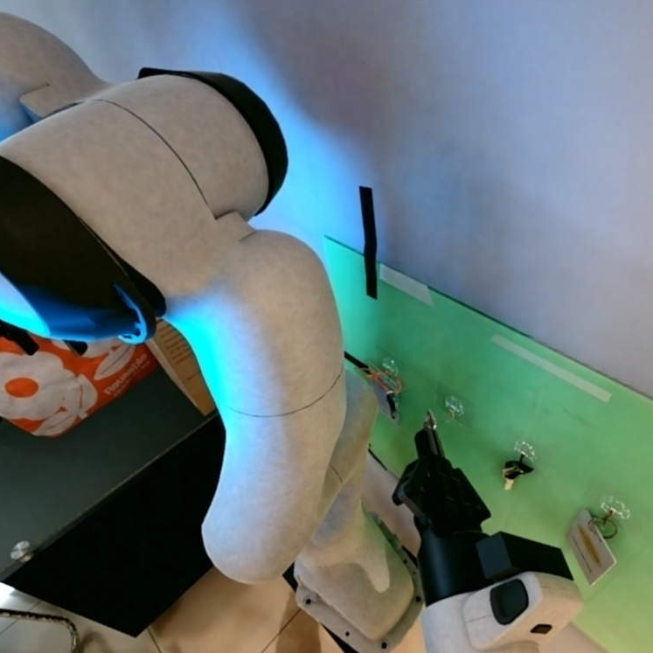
What's the camera depth reading for the spot at (649, 70) in inches? Answer: 7.5
Please estimate how far the spot at (406, 184) lies from the white card at (588, 549). Give it in inches. Answer: 16.6
Calculate the distance from the spot at (59, 179) to the card holder at (388, 394). Give it in inches. Answer: 18.1
At what distance from the camera does the white card at (588, 549) appear in inches? Answer: 16.3
